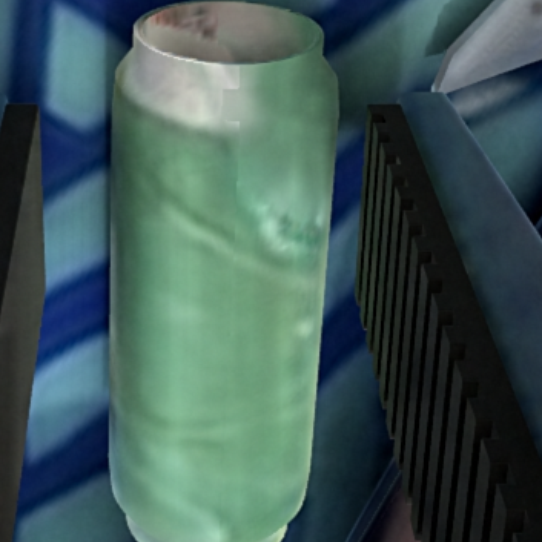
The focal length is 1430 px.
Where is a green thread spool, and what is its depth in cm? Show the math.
Location: (185, 458)
Endpoints: (110, 281), (325, 287)
Apparent size = sqrt((325 - 110)^2 + (287 - 281)^2) = 215 px
Actual size ≈ 2.1 cm
Depth = focal length * actual size / apparent size = 1430 * 2.1 / 215 = 14.0 cm
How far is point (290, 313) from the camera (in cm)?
13.6
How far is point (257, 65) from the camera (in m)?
0.125
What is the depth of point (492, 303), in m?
0.098
